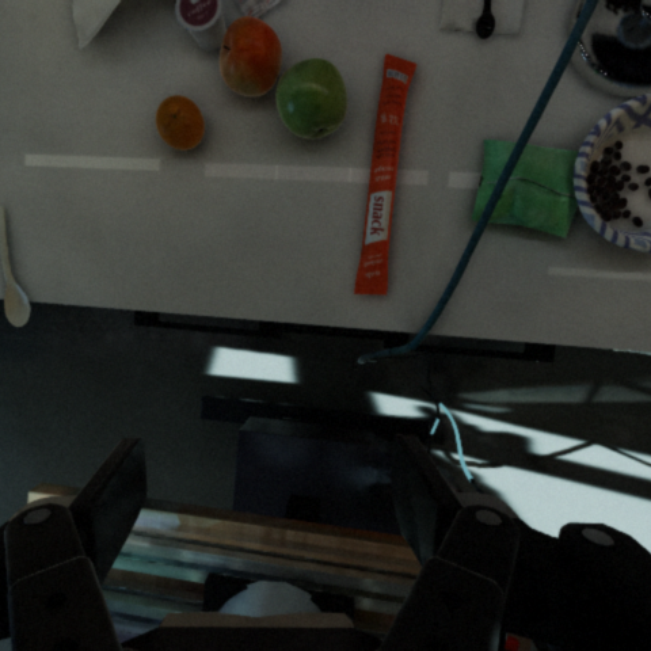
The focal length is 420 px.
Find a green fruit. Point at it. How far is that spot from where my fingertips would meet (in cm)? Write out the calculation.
Where the fingertips would meet: pixel (270, 449), depth ~ 14.2 cm
Green fruit: pixel (315, 117), depth ~ 41.0 cm
Forward = object depth - fingertip depth = 41.0 - 14.2 = 26.8 cm
Right of the fingertips ~ 3.4 cm
Down from the fingertips ~ -24.5 cm
Total distance = sqrt(forward**2 + right**2 + down**2) = sqrt(26.8**2 + 3.4**2 + (-24.5)**2) = 36.5 cm
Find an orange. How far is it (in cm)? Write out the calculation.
Pixel: (181, 134)
Edge pixels: (163, 139), (197, 105)
Size in pixels = sqrt((197 - 163)**2 + (139 - 105)**2) = 48 px
True size ~ 5.1 cm
Distance = focal length * true size / size in pixels = 420 * 5.1 / 48 = 44.6 cm
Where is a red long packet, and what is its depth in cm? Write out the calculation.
Pixel: (385, 158)
Edge pixels: (370, 294), (400, 58)
Size in pixels = sqrt((400 - 370)**2 + (294 - 58)**2) = 238 px
True size ~ 25.1 cm
Distance = focal length * true size / size in pixels = 420 * 25.1 / 238 = 44.3 cm
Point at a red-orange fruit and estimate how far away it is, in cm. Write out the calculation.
Pixel: (259, 63)
Edge pixels: (219, 56), (281, 56)
Size in pixels = 281 - 219 = 62 px
True size ~ 6.6 cm
Distance = focal length * true size / size in pixels = 420 * 6.6 / 62 = 44.7 cm
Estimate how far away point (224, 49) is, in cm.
43.9
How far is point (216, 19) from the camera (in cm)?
43.3
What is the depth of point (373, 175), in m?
0.456
